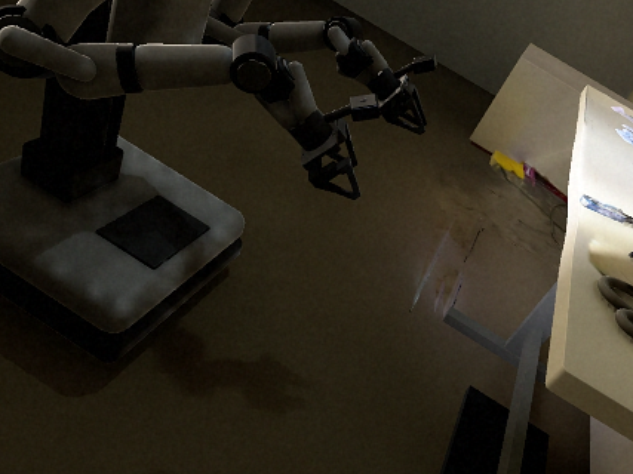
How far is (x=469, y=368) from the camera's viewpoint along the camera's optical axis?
5.301ft

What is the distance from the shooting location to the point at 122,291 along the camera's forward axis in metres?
1.143

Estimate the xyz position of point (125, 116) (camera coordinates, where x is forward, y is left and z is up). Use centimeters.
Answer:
(195.0, 62.1, 39.9)

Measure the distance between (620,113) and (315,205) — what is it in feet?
3.312

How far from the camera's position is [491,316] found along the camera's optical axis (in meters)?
1.840

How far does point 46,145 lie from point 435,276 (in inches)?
47.32

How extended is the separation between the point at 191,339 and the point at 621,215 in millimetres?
971

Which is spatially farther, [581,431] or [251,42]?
[581,431]

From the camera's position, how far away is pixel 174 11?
0.986 metres

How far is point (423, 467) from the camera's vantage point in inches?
51.63

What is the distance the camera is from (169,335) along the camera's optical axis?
1353 millimetres

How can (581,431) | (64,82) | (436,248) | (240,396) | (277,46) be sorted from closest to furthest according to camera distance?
1. (64,82)
2. (277,46)
3. (240,396)
4. (581,431)
5. (436,248)

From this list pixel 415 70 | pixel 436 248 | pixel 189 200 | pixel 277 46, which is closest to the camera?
pixel 415 70

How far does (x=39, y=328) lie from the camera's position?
125.8cm

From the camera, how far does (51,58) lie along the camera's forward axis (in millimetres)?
736

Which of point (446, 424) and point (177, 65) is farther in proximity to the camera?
point (446, 424)

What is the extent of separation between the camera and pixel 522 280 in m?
2.075

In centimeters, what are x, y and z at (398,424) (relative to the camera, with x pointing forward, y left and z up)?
(138.0, -20.3, -45.8)

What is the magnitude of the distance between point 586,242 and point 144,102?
1.718 metres

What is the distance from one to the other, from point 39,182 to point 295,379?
0.709 meters

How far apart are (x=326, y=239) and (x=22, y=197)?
2.875ft

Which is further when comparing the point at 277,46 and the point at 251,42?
the point at 277,46

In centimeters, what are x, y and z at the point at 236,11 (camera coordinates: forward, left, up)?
(115.6, 15.6, 45.3)
